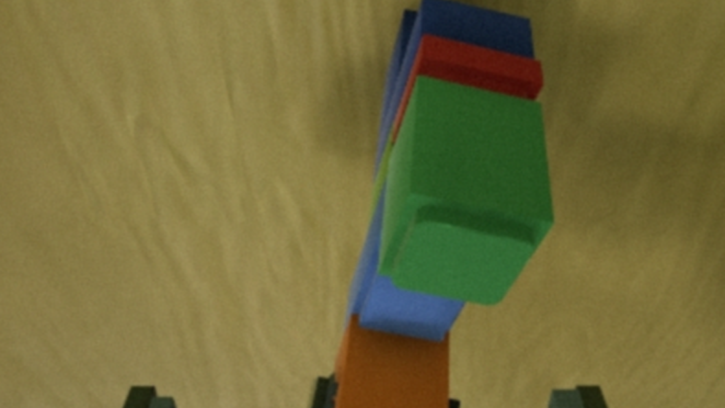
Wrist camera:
### what is distance of the green brick @ (471, 232) to the camera
A rough figure will do.
Approximately 6 inches.

### How far are the green brick @ (471, 232) and the red brick @ (457, 61) from each other? A rough figure will do.
Approximately 2 inches.

### Which one is less deep in the scene, the spot at (420, 228) or the red brick @ (457, 61)?
The spot at (420, 228).

### What's the distance from my viewpoint to the spot at (459, 48)? A rough figure will do.
Approximately 7 inches.

### Ranking the spot at (103, 366) and the spot at (131, 226) by distance from the camera, which comes out farther?
The spot at (103, 366).

### Report the point-to-point distance between the spot at (367, 92) and the spot at (420, 228). A rough figure will do.
Approximately 6 inches.

